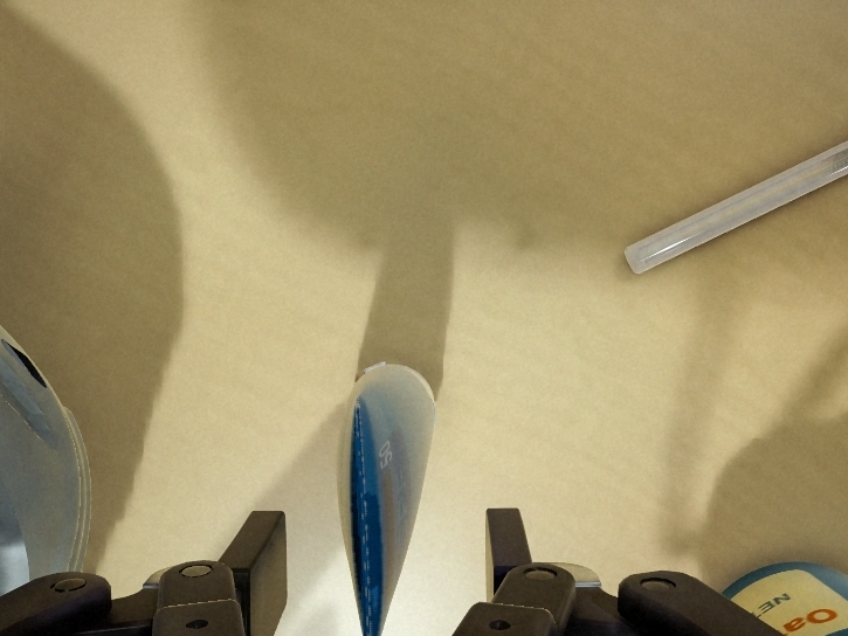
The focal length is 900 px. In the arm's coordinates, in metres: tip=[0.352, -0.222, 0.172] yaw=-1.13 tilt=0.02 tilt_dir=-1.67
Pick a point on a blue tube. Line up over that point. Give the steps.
Blue tube: pixel (402, 435)
Where the gripper would land: (402, 447)
Offset right in the image ≈ 0.003 m
Offset up in the image ≈ 0.024 m
Image right, in the arm's axes = (cos(yaw), sin(yaw)) = (cos(-1.13), sin(-1.13)) = (0.427, -0.904)
Image up, in the arm's axes = (-sin(yaw), cos(yaw)) = (0.904, 0.427)
Move = offset right × image right + offset up × image up = 0.003 × (0.427, -0.904) + 0.024 × (0.904, 0.427) = (0.023, 0.008) m
Target = tip + move = (0.352, -0.222) + (0.023, 0.008) = (0.375, -0.214) m
Length of the move = √(0.023² + 0.008²) = 0.024 m
Lined up already (within 0.02 m)? 0.024 ≥ 0.02, so no
